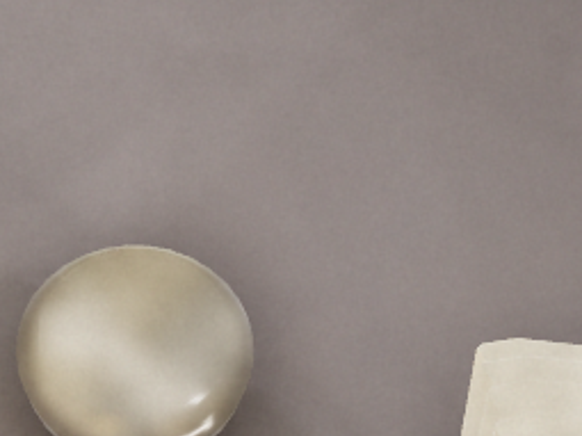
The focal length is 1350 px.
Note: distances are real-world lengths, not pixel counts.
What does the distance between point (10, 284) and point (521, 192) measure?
0.256 feet

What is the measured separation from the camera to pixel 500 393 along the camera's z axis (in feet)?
0.421

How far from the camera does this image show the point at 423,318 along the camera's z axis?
19.5 centimetres

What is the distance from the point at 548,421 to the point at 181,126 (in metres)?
0.102

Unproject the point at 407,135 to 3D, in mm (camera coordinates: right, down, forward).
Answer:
(18, -13, 213)

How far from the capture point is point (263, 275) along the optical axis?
0.645 ft

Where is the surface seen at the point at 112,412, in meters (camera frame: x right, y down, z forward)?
(-0.020, 0.022, 0.149)

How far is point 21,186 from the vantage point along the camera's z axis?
20.1 centimetres

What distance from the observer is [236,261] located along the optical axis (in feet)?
0.648

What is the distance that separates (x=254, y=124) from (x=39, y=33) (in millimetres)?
39

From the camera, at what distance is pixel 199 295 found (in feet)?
0.520

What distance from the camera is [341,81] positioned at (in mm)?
218

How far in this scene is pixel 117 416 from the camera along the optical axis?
0.490 feet

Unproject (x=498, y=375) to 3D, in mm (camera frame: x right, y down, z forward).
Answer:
(20, 15, 133)

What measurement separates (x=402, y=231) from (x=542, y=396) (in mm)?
78

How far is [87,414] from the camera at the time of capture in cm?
15.0
